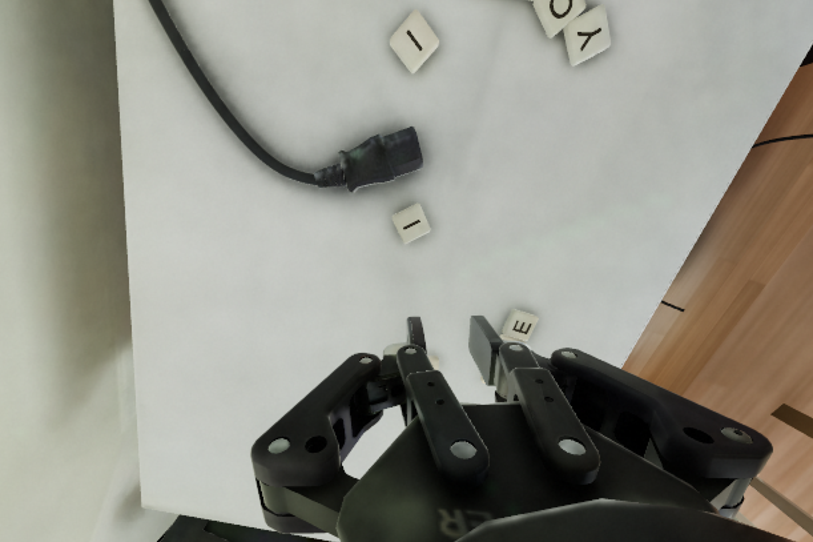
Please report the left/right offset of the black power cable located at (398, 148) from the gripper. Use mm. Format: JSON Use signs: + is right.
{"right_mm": -25}
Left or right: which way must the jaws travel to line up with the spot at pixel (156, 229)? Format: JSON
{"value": "left"}
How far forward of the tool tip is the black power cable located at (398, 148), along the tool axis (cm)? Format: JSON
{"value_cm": 2.6}
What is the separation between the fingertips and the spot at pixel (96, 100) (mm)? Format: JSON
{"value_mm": 313}
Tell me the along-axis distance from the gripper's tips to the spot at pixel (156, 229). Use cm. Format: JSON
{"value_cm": 4.7}
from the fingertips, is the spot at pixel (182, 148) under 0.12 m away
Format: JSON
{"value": false}
